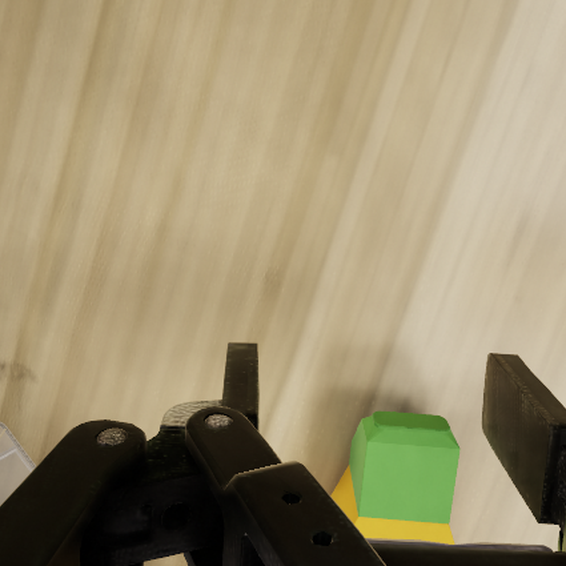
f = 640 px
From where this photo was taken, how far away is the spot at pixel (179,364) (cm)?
Maybe 25.4 cm.

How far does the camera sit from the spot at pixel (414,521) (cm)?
That's 23.6 cm.

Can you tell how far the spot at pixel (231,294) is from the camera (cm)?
24.5 cm, roughly.

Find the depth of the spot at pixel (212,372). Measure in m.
Estimated at 0.255 m.

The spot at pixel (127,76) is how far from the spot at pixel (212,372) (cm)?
Straight line: 11.6 cm.

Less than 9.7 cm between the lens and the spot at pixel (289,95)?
nope

